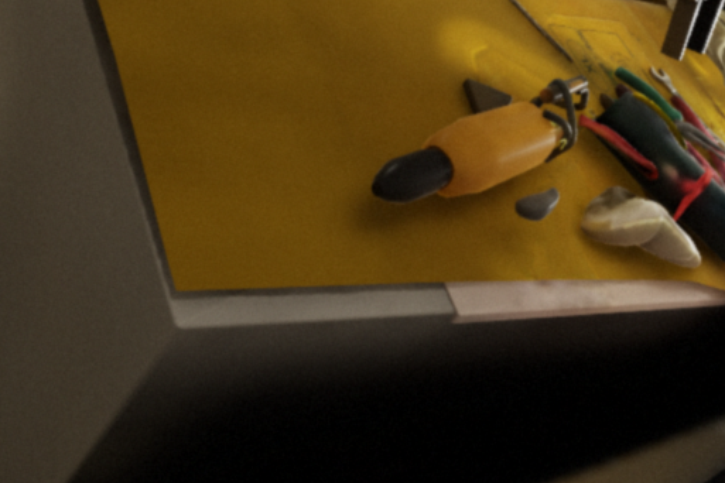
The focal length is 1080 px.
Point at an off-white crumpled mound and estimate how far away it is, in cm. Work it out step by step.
Pixel: (642, 219)
Opposite edges: (586, 207), (689, 237)
Size in pixels = √((689 − 586)² + (237 − 207)²) = 107 px
True size ≈ 10.9 cm
Depth = focal length × true size / size in pixels = 1080 × 10.9 / 107 = 110.0 cm
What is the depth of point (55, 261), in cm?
93.0
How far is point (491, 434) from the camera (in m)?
1.21
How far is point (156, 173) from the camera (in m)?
0.83
